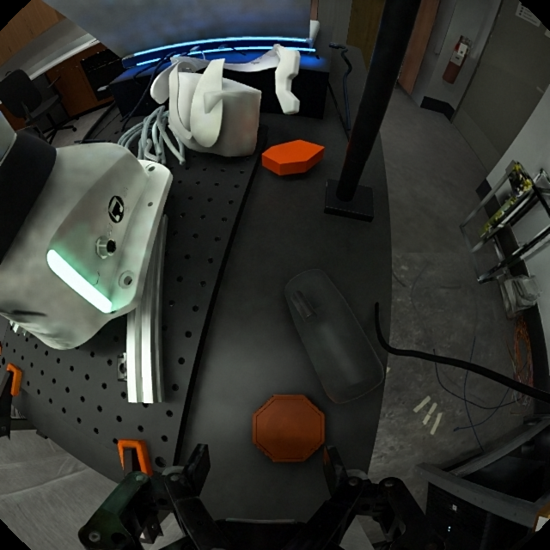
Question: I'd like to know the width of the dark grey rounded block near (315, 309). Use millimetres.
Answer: 48 millimetres

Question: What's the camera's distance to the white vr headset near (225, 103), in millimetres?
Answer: 228 millimetres

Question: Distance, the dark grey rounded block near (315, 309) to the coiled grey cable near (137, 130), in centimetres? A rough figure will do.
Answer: 41 centimetres

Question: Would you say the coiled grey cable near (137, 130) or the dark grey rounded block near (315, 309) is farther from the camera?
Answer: The coiled grey cable

